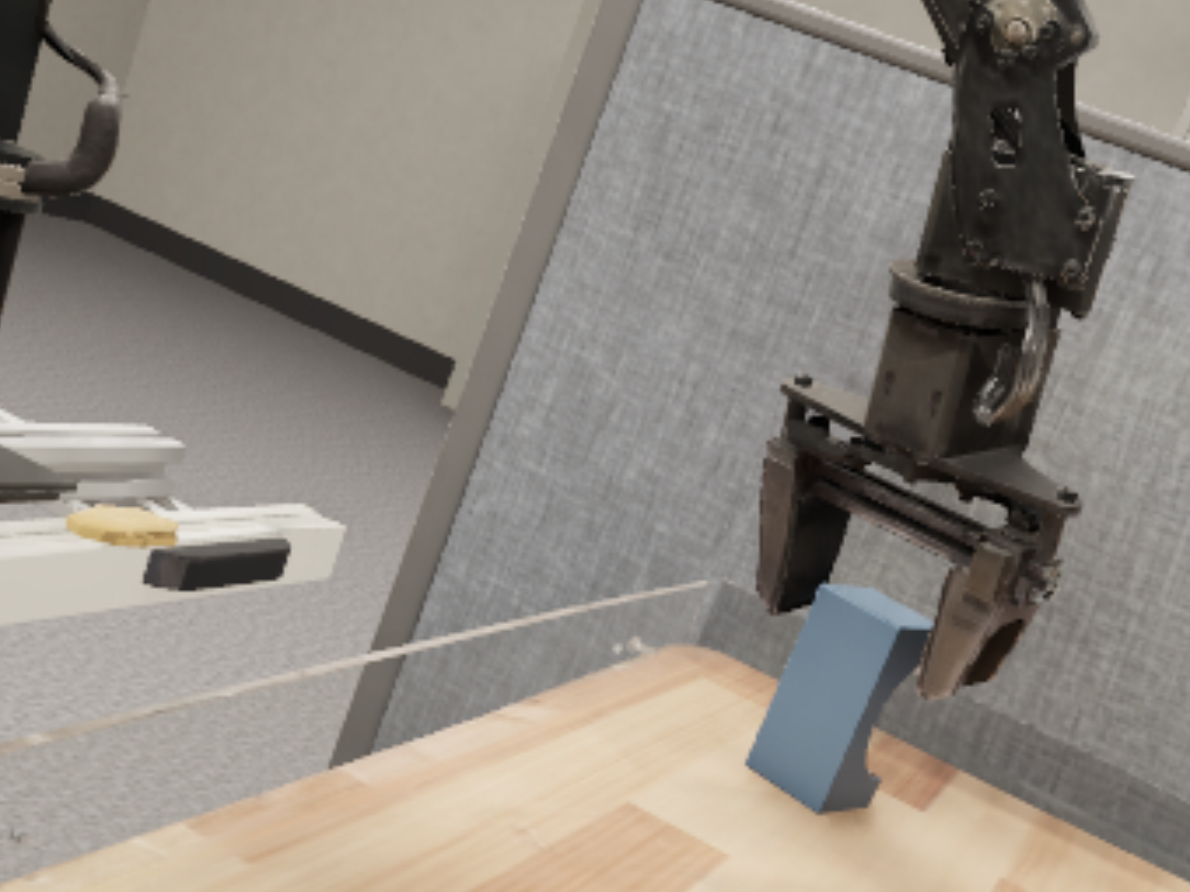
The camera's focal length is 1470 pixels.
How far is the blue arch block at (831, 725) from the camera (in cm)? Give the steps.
Actual span ≈ 6.5 cm
Edges: (800, 800), (886, 598)
Span in the image = √((886 - 800)² + (800 - 598)²) = 220 px
Depth = focal length × actual span / span in the image = 1470 × 6.5 / 220 = 43.4 cm
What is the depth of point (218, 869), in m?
0.28
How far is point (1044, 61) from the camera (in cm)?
34.1
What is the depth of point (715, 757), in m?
0.44
